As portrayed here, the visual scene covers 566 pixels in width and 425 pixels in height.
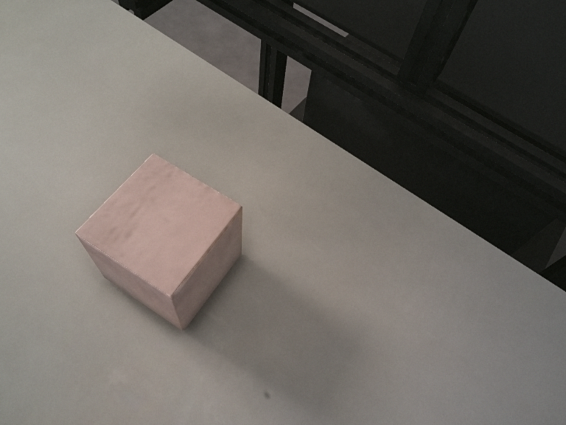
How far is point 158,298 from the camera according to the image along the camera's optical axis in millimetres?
238

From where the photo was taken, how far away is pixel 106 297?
0.278 metres

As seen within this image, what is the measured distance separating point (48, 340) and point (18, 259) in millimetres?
56

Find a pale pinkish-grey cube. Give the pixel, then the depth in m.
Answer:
(181,235), 0.235 m

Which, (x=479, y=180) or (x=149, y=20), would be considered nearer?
(x=479, y=180)

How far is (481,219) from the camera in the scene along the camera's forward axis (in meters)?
0.688

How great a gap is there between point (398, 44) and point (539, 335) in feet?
0.921

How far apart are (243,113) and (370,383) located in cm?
20.8

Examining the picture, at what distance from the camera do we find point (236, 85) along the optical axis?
368 mm

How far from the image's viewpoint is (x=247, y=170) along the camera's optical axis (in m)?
0.330

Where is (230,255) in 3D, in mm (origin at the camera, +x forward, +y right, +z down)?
(275, -31, 25)

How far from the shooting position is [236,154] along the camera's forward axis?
0.336 m

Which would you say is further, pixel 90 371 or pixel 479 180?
pixel 479 180

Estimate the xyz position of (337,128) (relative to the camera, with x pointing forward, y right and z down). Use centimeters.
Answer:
(74.8, 8.7, -13.3)

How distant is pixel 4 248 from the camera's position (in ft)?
0.942

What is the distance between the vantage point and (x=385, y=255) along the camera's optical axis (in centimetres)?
30.7

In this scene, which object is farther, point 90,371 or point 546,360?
point 546,360

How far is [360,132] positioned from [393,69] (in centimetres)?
29.0
